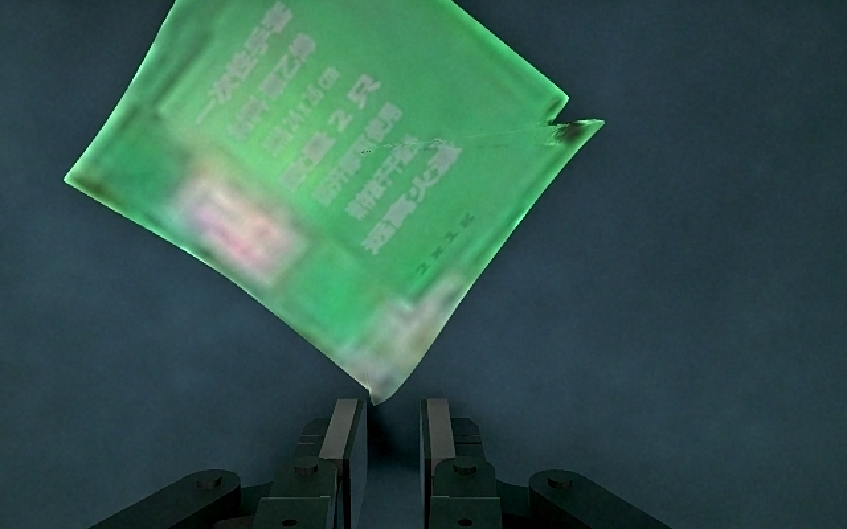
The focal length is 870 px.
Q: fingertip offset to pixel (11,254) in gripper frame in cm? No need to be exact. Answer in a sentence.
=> The move is 9 centimeters left, 5 centimeters up and 1 centimeter forward.
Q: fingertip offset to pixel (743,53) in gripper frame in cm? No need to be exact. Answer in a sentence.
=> The move is 8 centimeters right, 9 centimeters up and 1 centimeter forward.
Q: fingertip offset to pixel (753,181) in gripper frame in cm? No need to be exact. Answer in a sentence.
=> The move is 9 centimeters right, 6 centimeters up and 1 centimeter forward.
